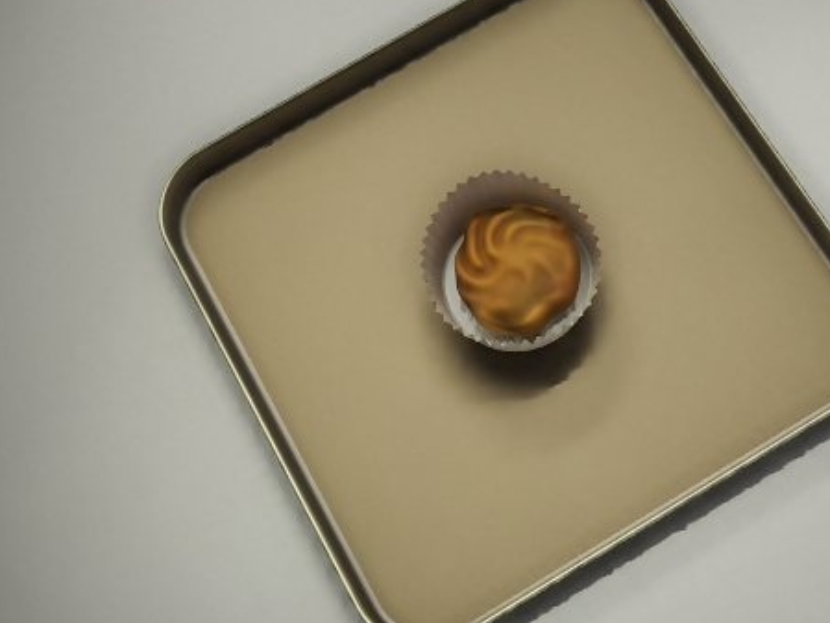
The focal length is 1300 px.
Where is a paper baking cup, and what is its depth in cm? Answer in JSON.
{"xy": [527, 193], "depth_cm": 42.5}
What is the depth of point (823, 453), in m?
0.41
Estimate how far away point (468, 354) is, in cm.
42.5
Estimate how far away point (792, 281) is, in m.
0.42
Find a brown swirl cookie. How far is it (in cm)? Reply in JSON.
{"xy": [531, 252], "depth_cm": 41.6}
